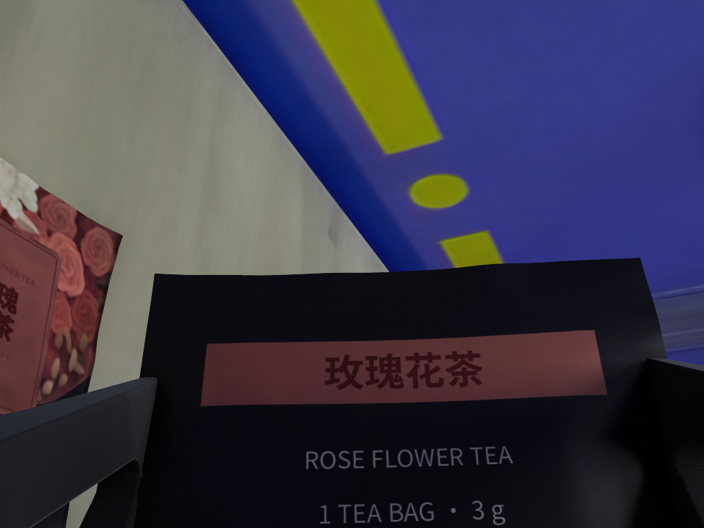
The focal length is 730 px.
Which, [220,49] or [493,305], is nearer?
[493,305]

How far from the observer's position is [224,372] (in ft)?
0.36

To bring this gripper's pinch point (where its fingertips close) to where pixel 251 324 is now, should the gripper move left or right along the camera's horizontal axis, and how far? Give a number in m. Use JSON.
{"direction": "left", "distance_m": 0.023}

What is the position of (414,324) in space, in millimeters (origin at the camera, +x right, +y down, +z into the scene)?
(10, 9, 115)

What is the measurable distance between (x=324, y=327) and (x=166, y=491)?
0.03 metres

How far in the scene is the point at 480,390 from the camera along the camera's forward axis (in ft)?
0.36

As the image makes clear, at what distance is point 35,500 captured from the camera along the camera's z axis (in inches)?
2.83

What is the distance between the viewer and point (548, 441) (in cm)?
10.5

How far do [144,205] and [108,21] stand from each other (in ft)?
0.22

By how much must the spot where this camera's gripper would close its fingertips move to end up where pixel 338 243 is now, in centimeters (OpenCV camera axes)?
(-1.6, -3.5, 31.5)

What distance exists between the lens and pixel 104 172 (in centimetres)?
24.0

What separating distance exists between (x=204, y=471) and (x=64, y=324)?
117mm

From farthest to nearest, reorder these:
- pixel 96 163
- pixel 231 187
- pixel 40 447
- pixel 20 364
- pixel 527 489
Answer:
pixel 231 187 > pixel 96 163 > pixel 20 364 > pixel 527 489 > pixel 40 447

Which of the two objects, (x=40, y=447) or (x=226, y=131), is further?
(x=226, y=131)

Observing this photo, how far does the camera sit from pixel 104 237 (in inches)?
9.02

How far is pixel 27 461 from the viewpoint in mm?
70

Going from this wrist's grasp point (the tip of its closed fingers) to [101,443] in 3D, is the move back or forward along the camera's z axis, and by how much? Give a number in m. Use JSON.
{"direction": "back", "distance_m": 0.028}

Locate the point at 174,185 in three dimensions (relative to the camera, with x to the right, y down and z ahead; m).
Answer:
(-0.068, -0.030, 0.278)

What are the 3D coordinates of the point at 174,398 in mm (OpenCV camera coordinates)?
(-27, 20, 109)

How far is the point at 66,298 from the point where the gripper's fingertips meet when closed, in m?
0.13

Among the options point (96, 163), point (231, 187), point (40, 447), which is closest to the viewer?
point (40, 447)

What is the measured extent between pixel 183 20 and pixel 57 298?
6.14 inches

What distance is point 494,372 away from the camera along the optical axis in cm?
11.0

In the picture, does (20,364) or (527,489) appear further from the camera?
(20,364)

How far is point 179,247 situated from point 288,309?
0.541 feet

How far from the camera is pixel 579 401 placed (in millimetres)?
108
